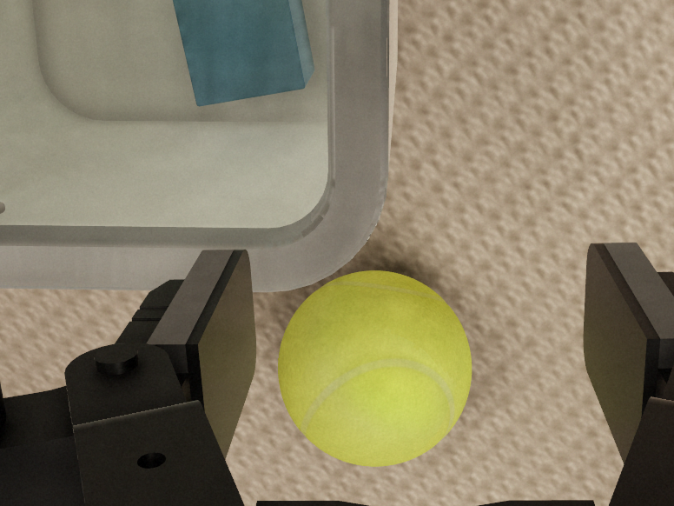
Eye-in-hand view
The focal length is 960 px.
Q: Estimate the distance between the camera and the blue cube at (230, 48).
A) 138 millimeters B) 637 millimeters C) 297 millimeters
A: C)
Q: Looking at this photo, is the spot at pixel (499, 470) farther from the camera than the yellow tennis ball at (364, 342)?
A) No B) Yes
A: B)
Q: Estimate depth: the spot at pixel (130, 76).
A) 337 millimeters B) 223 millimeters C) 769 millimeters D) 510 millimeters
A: A)
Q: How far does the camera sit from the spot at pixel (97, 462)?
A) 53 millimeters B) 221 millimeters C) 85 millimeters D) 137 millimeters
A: C)
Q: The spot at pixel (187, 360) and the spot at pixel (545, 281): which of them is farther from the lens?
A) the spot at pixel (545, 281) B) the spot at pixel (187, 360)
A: A)
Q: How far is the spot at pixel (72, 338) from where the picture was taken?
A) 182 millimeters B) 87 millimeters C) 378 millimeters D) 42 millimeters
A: C)
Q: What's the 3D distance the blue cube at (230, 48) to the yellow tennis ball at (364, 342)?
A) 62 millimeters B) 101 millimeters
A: B)
